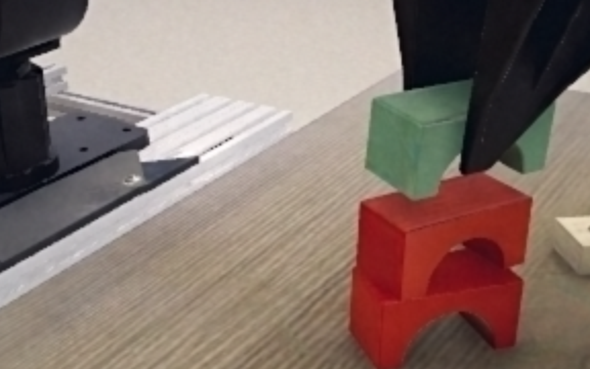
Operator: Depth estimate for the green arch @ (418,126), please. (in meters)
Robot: 0.30
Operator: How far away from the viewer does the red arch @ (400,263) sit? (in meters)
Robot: 0.32
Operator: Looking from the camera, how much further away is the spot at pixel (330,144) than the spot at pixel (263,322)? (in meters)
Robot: 0.18
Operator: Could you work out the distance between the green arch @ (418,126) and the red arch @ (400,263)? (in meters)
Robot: 0.05
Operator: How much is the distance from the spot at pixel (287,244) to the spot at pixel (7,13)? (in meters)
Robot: 0.17
